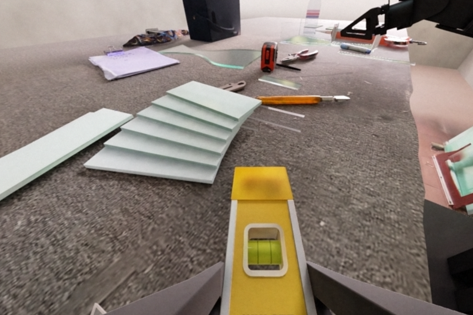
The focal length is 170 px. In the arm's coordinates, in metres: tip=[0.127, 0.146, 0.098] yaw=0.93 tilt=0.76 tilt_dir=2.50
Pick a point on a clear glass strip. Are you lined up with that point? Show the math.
Clear glass strip: pixel (273, 114)
Where the gripper would land if it went straight down: (261, 291)
Offset right in the picture ~ 0.028 m
Offset up in the picture ~ 0.190 m
Picture right, in the arm's axes = (cos(yaw), sin(yaw)) = (cos(0.93), sin(0.93)) = (0.598, 0.802)
Picture up, in the arm's axes = (-sin(yaw), cos(yaw)) = (-0.802, 0.598)
Move = offset right * picture right + offset up * picture up = 0.028 * (0.598, 0.802) + 0.190 * (-0.802, 0.598) = (-0.136, 0.136) m
New position = tip + move = (0.127, 0.146) + (-0.136, 0.136) = (-0.009, 0.282) m
Length of the move = sqrt((-0.136)**2 + 0.136**2) = 0.192 m
Lined up (within 0.02 m)? 0.192 >= 0.02, so no
